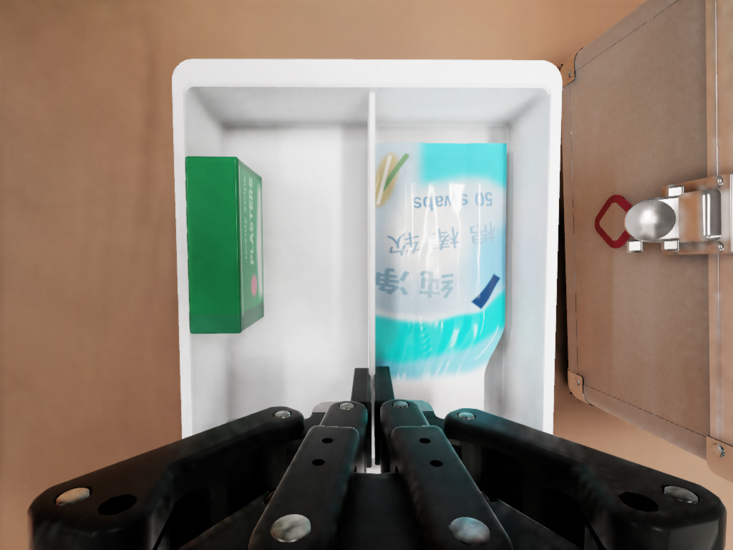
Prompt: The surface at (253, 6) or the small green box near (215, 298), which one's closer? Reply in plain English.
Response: The small green box near (215, 298) is nearer the lens.

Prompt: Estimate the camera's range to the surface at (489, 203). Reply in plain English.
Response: Somewhere near 0.155 m.

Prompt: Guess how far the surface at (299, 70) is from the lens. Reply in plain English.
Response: I'd estimate 0.136 m.

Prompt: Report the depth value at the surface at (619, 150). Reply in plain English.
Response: Around 0.222 m.

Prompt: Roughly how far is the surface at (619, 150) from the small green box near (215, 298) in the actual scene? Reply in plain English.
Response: Somewhere around 0.237 m.

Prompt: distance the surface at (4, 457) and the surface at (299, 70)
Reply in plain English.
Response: Around 0.277 m, point to point.

